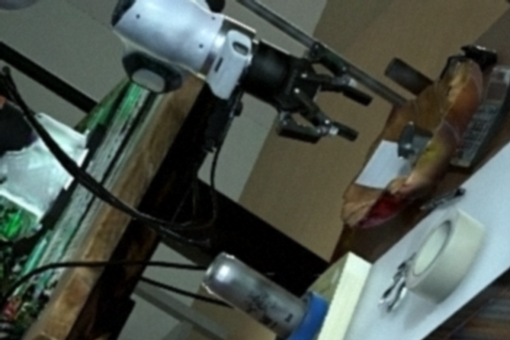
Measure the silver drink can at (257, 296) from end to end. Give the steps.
Physical size ≈ 14.3 cm
Edge pixels: (209, 266), (299, 323)
Apparent size = √((299 - 209)² + (323 - 266)²) = 107 px
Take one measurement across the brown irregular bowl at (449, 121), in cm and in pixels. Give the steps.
Physical size ≈ 27.0 cm
Edge pixels: (360, 227), (472, 61)
Apparent size = √((472 - 360)² + (227 - 61)²) = 200 px
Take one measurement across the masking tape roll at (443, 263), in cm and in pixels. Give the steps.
Physical size ≈ 11.2 cm
Edge pixels: (419, 296), (471, 218)
Apparent size = √((471 - 419)² + (296 - 218)²) = 94 px
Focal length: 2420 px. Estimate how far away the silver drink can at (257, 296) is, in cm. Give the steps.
Distance = focal length · physical size / apparent size = 2420 · 14.3 / 107 = 323.4 cm
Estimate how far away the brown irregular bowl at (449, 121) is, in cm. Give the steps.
Distance = focal length · physical size / apparent size = 2420 · 27.0 / 200 = 326.7 cm
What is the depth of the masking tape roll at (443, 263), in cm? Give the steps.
Distance = focal length · physical size / apparent size = 2420 · 11.2 / 94 = 288.3 cm
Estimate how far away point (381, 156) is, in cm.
340.5
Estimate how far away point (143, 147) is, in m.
3.53
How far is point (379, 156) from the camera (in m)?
3.41
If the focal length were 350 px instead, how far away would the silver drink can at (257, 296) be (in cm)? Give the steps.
Distance = focal length · physical size / apparent size = 350 · 14.3 / 107 = 46.8 cm
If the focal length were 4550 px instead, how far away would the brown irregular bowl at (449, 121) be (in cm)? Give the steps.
Distance = focal length · physical size / apparent size = 4550 · 27.0 / 200 = 614.2 cm
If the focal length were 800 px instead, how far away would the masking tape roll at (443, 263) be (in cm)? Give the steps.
Distance = focal length · physical size / apparent size = 800 · 11.2 / 94 = 95.3 cm
